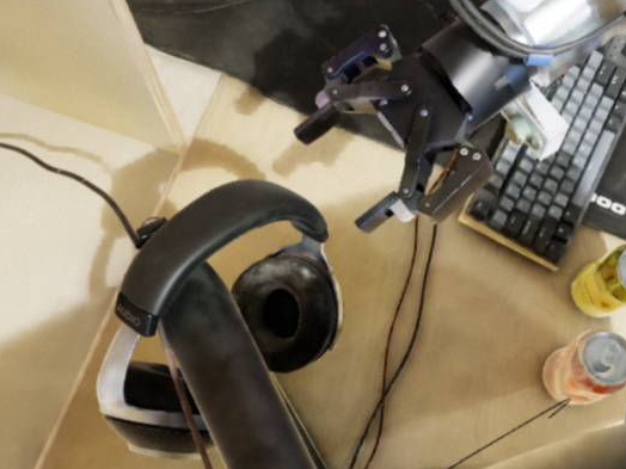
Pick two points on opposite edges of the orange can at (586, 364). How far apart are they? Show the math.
Actual size ≈ 6.8 cm
Edge pixels: (571, 341), (607, 396)
Size in the image = √((607 − 571)² + (396 − 341)²) = 66 px
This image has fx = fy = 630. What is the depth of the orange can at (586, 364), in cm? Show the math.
Distance = focal length × actual size ÷ size in the image = 630 × 6.8 ÷ 66 = 64.9 cm
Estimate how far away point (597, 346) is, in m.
0.625
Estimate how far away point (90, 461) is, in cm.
64.2
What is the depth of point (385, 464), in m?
0.680
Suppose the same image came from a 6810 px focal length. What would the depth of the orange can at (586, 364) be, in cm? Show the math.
Distance = focal length × actual size ÷ size in the image = 6810 × 6.8 ÷ 66 = 701.6 cm
